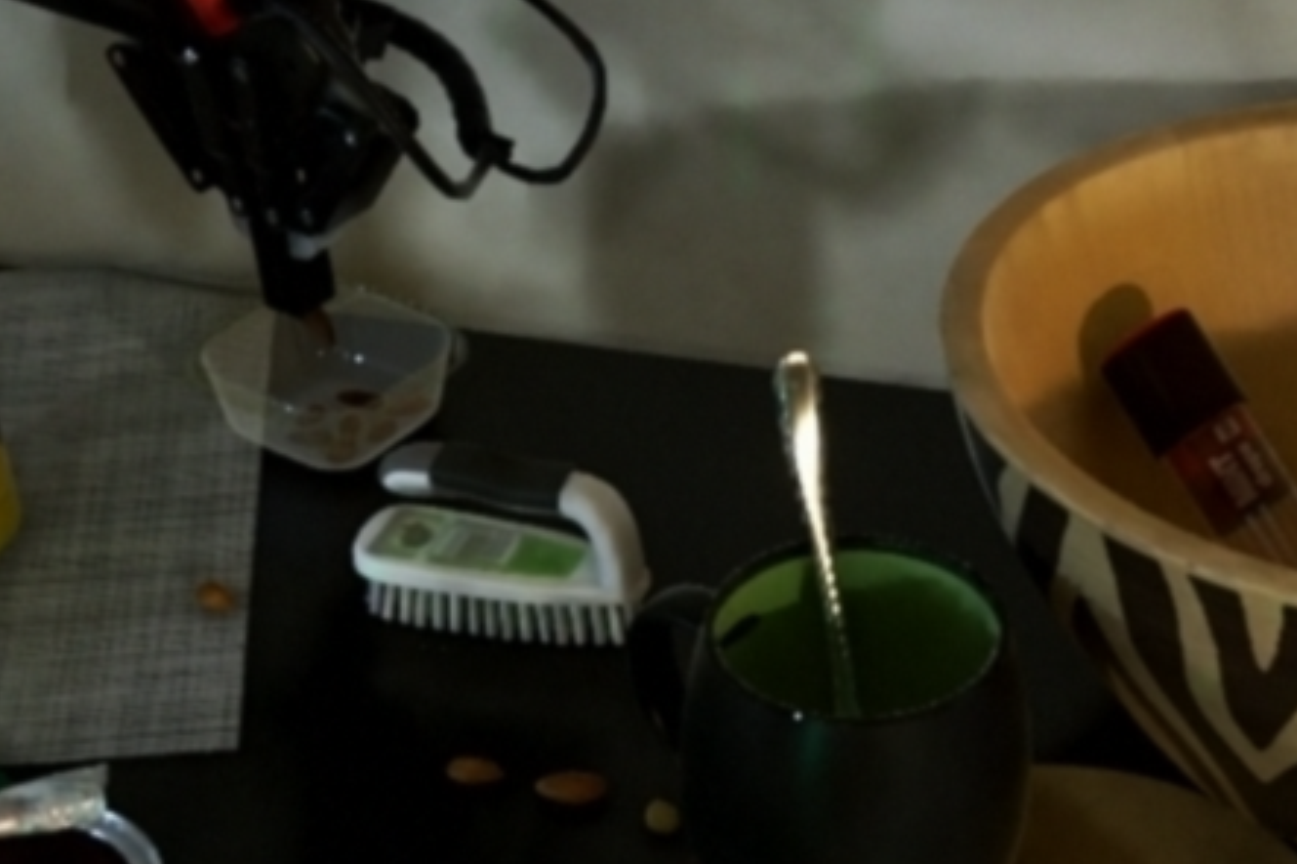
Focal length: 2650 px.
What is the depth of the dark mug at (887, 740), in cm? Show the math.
Actual span ~ 10.6 cm
Edge pixels: (682, 814), (1024, 691)
Apparent span = sqrt((1024 - 682)**2 + (814 - 691)**2) = 363 px
Depth = focal length * actual span / apparent span = 2650 * 10.6 / 363 = 77.4 cm
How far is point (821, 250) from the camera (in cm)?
105.8
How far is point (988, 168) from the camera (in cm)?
101.9
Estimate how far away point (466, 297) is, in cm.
110.9
